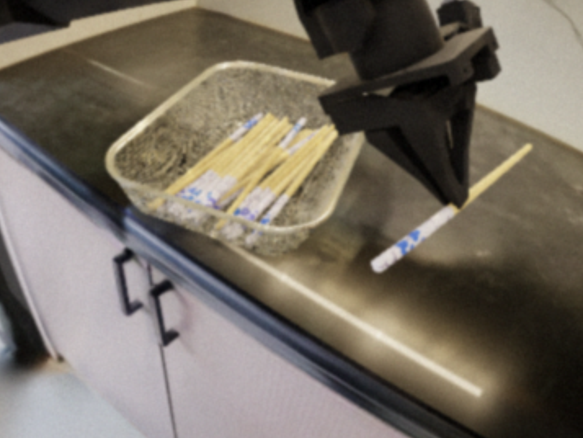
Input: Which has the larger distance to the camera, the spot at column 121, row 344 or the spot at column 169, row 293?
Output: The spot at column 121, row 344, by depth.
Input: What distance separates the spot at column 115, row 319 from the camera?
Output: Its depth is about 0.694 m.
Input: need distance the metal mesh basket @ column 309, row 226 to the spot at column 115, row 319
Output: The distance is about 0.455 m.
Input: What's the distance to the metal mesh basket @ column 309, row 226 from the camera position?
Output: Looks like 0.371 m.
